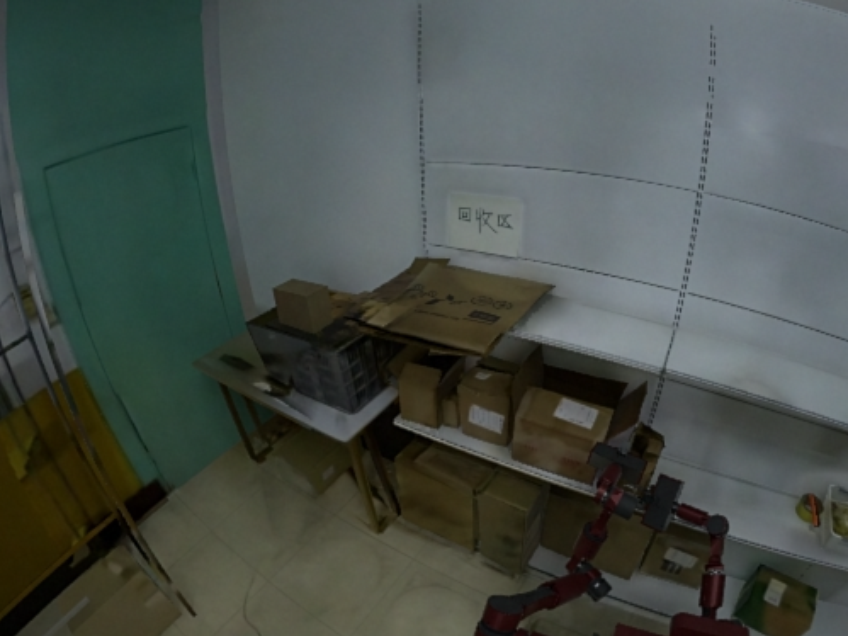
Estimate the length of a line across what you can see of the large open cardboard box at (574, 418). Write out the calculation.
True span ≈ 34.9 cm
Edges: (511, 396), (618, 434)
Span in the image = √((618 - 511)² + (434 - 396)²) = 114 px
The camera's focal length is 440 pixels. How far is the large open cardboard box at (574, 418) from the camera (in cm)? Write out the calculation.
Distance = focal length × true span / span in the image = 440 × 34.9 / 114 = 134.7 cm
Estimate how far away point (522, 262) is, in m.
1.386
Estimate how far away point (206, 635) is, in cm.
141.8
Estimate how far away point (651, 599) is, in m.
1.531
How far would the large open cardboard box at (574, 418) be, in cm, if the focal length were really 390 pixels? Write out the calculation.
Distance = focal length × true span / span in the image = 390 × 34.9 / 114 = 119.4 cm
